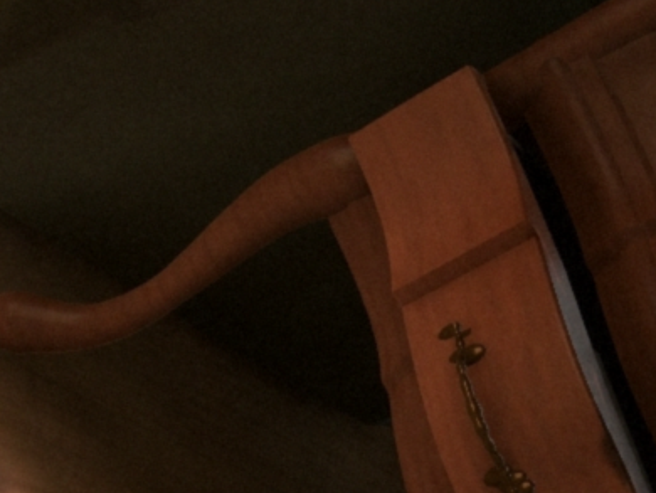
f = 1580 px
Query: What is the distance between pixel (84, 463) and pixel (554, 288), measured point to point? Use cm.
Result: 45.0 centimeters
Query: For pixel (22, 249) and pixel (554, 288), which is farther from the camera?
Result: Pixel (22, 249)
Query: Going by depth from the camera, is pixel (628, 414) the nearer one relative to pixel (492, 121)?
Result: No
Query: Say how far pixel (423, 357) is from pixel (22, 249). Use cm.
Result: 46.5 centimeters
Query: Estimate how far from the lens pixel (423, 357) is. Use cm.
Result: 87.6 centimeters
